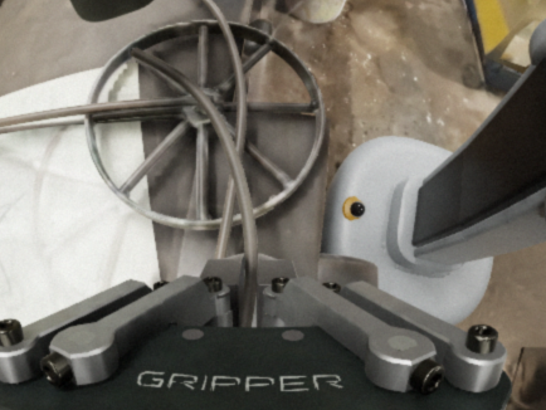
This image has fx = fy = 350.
- closer one? the surface at x=274, y=66 / the curved metal rod at x=237, y=68
= curved metal rod at x=237, y=68
- Say how far the curved grey rod at x=252, y=238 is from the metal wheel at x=101, y=113. (in millimeters) Number only.
= 137
- which is nearer, the metal wheel at x=101, y=113 or the curved grey rod at x=252, y=238
= curved grey rod
- Tell me if the surface at x=453, y=167 is beyond 1000 mm from the camera. True or false?
= False.
- The surface at x=130, y=284 is further than the surface at x=22, y=375 by how much in millimeters? Number only.
= 33
- Depth estimate for the surface at x=133, y=166, please. (in millimeters) Number only.
= 221
